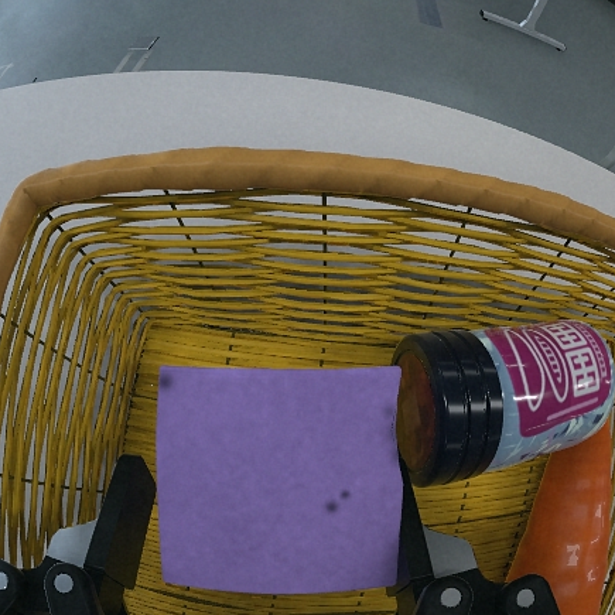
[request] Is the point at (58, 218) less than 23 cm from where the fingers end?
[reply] Yes.
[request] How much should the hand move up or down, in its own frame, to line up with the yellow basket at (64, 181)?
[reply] Move 7.8 cm up.
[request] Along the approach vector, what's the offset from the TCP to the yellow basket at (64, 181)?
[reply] 3.0 cm ahead.
